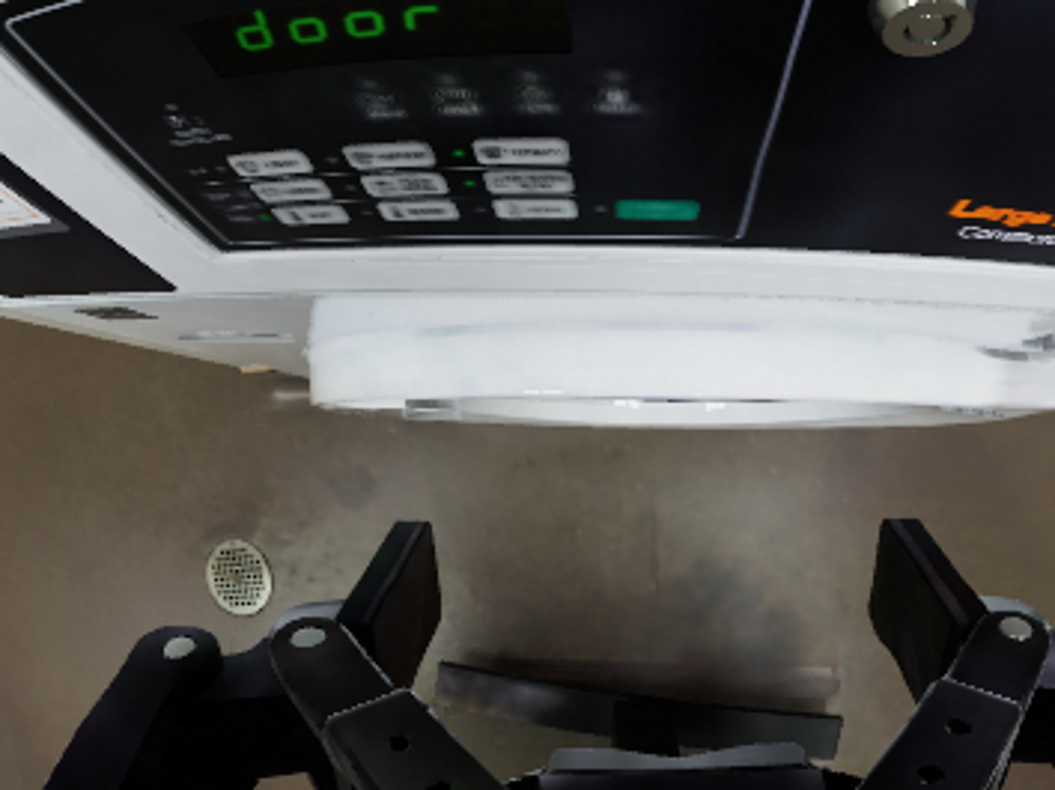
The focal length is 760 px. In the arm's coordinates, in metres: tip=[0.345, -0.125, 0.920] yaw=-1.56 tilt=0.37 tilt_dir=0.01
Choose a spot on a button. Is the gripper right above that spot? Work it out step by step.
Button: pixel (403, 156)
Going straight down, the gripper lands at: (627, 453)
Error right in the image ≈ -0.062 m
Error up in the image ≈ 0.091 m
Image right, in the arm's axes = (cos(yaw), sin(yaw)) = (cos(-1.56), sin(-1.56)) = (0.011, -1.000)
Image up, in the arm's axes = (-sin(yaw), cos(yaw)) = (1.000, 0.011)
Move = error right × image right + error up × image up = -0.062 × (0.011, -1.000) + 0.091 × (1.000, 0.011) = (0.090, 0.063) m
Goal = tip + move = (0.345, -0.125) + (0.090, 0.063) = (0.435, -0.062) m
Length of the move = √(0.090² + 0.063²) = 0.110 m
Lined up (within 0.02 m)? 0.110 ≥ 0.02, so no
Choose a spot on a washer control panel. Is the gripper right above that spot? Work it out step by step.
Washer control panel: pixel (743, 58)
Going straight down, the gripper lands at: (627, 453)
Error right in the image ≈ 0.018 m
Error up in the image ≈ 0.096 m
Image right, in the arm's axes = (cos(yaw), sin(yaw)) = (cos(-1.56), sin(-1.56)) = (0.011, -1.000)
Image up, in the arm's axes = (-sin(yaw), cos(yaw)) = (1.000, 0.011)
Move = error right × image right + error up × image up = 0.018 × (0.011, -1.000) + 0.096 × (1.000, 0.011) = (0.096, -0.017) m
Goal = tip + move = (0.345, -0.125) + (0.096, -0.017) = (0.441, -0.142) m
Length of the move = √(0.096² + (-0.017)²) = 0.097 m
Lined up (within 0.02 m)? 0.097 ≥ 0.02, so no
